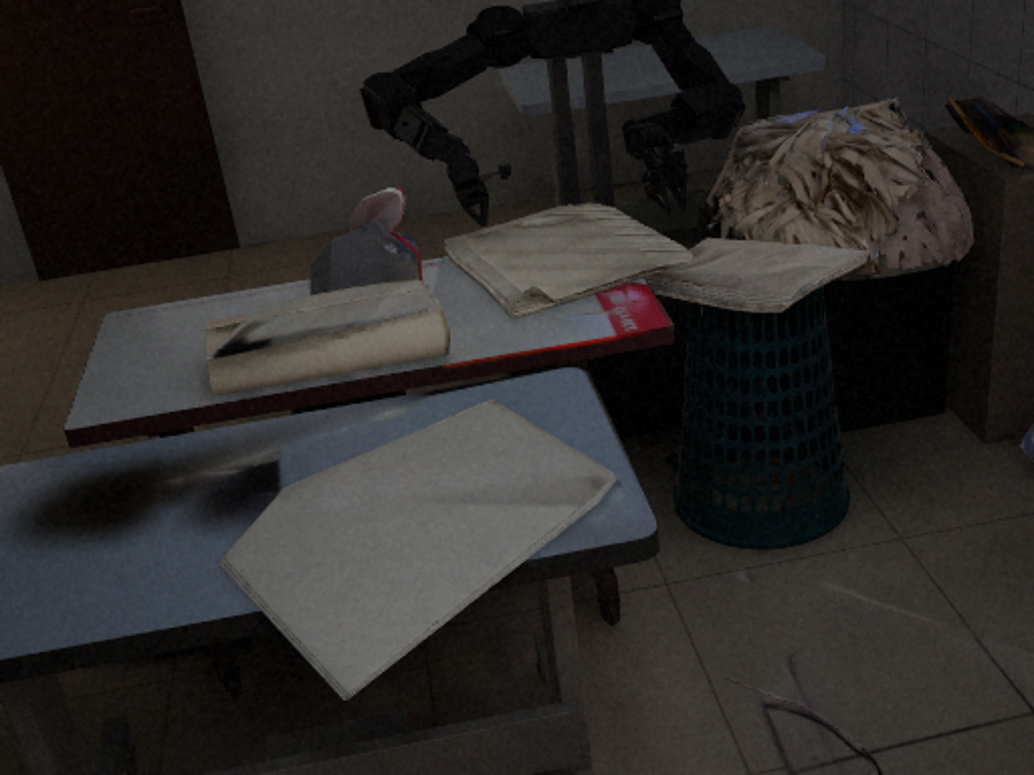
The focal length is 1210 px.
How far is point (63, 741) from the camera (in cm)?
209.7
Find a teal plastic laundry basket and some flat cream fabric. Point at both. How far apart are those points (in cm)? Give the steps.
Teal plastic laundry basket: at (760, 432), depth ≈ 328.5 cm
Flat cream fabric: at (406, 574), depth ≈ 177.6 cm
Difference in the image plane ≈ 83.3 cm
Depth difference = 328.5 - 177.6 = 150.9 cm
Total distance = sqrt(difference in the image plane^2 + depth difference^2) = sqrt(83.3^2 + 150.9^2) = 172.4 cm
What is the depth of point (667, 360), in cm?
335.1
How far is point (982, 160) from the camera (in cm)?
301.7
